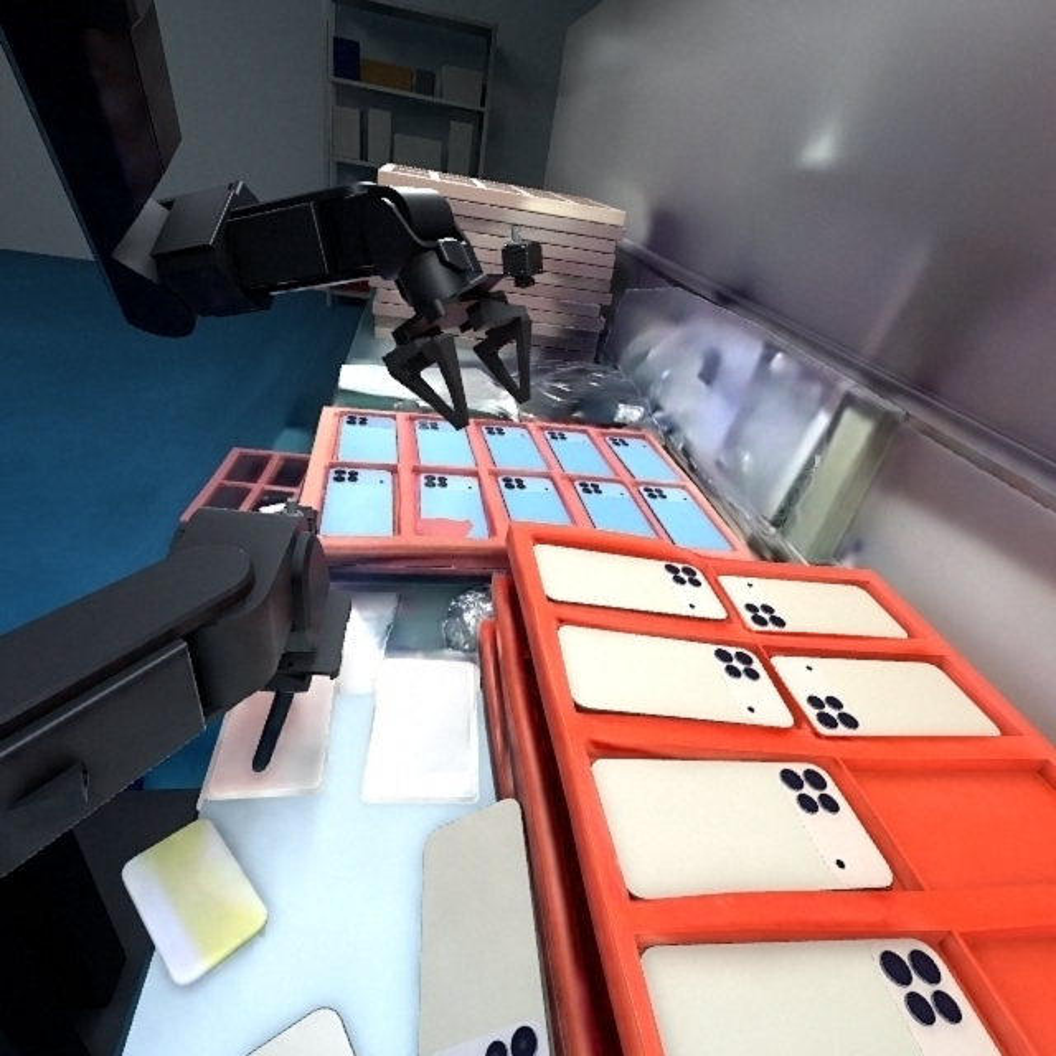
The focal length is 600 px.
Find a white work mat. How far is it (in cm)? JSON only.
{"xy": [334, 890], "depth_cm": 38.8}
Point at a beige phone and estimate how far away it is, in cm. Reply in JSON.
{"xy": [505, 992], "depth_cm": 32.2}
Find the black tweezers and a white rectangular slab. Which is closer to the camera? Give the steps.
Black tweezers: at (258, 759), depth ≈ 43.4 cm
White rectangular slab: at (426, 692), depth ≈ 52.6 cm
Compare the depths: 43.4 < 52.6
Closer to the camera: black tweezers
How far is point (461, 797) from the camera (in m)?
0.453
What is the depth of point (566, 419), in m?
1.107
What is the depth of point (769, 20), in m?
0.999
